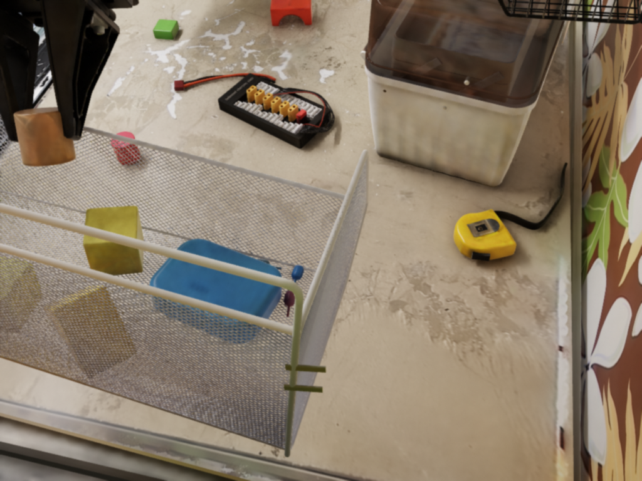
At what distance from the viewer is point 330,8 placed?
1017 mm

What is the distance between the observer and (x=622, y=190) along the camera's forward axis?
0.648 m

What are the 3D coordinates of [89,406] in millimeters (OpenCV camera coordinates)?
(-221, 158, 628)

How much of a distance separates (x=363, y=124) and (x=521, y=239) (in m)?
0.256

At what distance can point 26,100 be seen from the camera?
38.9 cm

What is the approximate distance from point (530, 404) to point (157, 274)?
0.393 meters

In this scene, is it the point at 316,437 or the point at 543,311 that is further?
the point at 543,311

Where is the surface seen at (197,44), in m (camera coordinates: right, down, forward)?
(-0.183, -0.291, 0.976)

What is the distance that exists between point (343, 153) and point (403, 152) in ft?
0.258

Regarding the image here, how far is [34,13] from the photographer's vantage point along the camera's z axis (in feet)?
1.295

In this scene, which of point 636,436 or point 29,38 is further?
point 636,436

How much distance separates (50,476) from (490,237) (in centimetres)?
50.5

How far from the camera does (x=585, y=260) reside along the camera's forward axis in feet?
2.410

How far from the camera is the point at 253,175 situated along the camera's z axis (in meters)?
0.407

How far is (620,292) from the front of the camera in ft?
1.937

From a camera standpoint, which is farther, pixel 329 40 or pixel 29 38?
pixel 329 40

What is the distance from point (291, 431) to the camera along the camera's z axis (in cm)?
31.0
